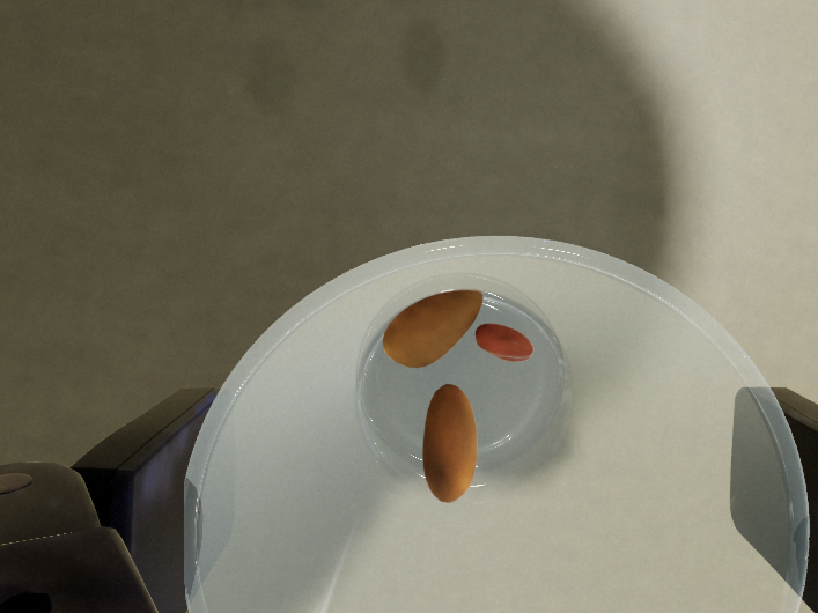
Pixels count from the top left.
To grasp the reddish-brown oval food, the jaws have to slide right.
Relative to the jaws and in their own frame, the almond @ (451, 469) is 3 millimeters left, 17 millimeters down and 28 millimeters forward.
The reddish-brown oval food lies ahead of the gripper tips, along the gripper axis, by 28 millimeters.
